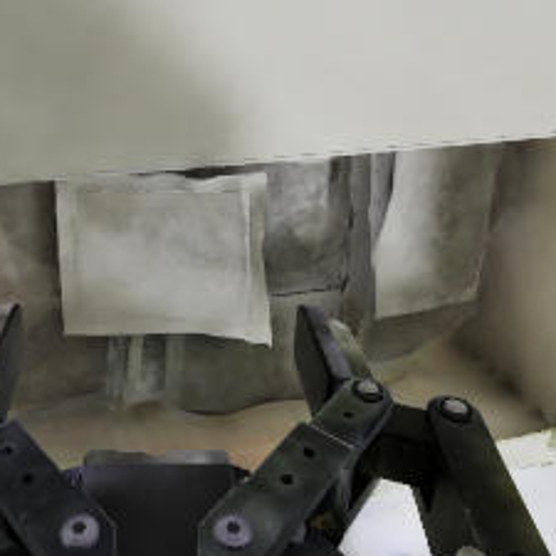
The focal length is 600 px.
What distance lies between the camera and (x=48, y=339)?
0.236 meters

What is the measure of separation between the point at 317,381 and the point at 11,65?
11.5 centimetres

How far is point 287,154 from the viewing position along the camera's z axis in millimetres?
170

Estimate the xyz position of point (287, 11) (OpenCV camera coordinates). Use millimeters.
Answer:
(2, -70, 153)

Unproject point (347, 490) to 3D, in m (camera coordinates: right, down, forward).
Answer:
(0.013, 0.045, 0.142)

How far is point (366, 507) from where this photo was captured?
65.3cm

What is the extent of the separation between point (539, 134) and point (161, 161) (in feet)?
0.378

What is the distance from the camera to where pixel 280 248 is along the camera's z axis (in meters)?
0.251

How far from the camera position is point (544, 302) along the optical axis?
0.904 ft

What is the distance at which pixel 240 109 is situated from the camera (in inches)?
6.30

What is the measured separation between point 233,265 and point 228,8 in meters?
0.097

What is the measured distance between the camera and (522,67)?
0.608 ft

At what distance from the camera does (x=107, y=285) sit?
0.718 feet
